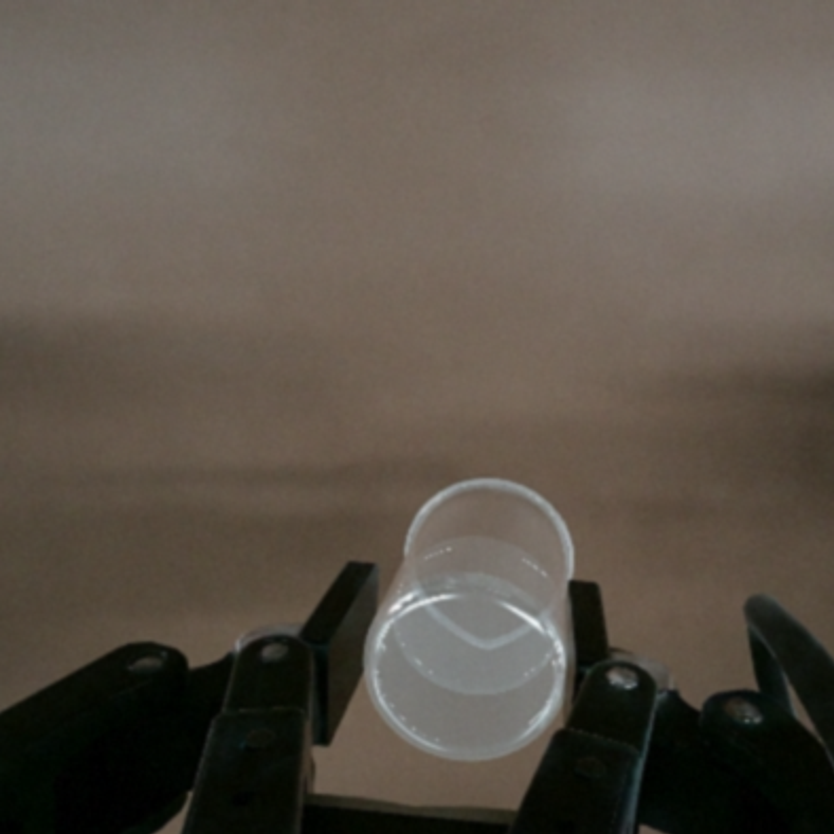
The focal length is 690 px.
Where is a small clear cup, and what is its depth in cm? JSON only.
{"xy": [458, 638], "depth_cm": 13.9}
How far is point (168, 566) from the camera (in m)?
0.253
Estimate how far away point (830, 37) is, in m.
0.223
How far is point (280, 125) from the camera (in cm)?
21.8
